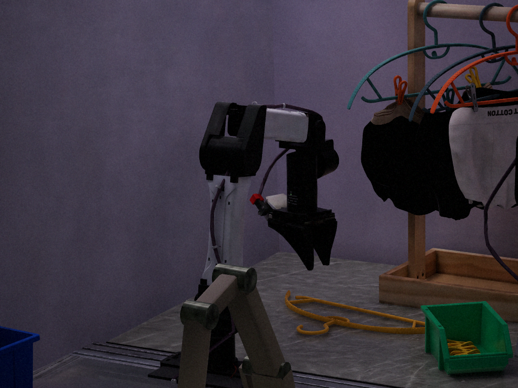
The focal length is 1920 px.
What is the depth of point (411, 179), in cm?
372.1
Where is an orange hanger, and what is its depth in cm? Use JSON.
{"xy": [506, 57], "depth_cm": 359.7}
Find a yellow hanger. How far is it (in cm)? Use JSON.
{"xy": [341, 323], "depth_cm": 360.1}
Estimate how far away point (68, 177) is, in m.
3.426
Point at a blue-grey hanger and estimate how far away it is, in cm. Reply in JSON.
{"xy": [432, 80], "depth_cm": 360.4}
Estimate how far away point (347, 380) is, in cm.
330.2
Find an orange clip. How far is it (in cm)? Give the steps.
Pixel: (401, 97)
Endpoints: (399, 75), (402, 101)
Span in pixels = sqrt((402 - 399)^2 + (101 - 75)^2) = 26 px
Physical span: about 5.0 cm
Distance = focal length * physical span / span in pixels = 1920 * 5.0 / 26 = 369.2 cm
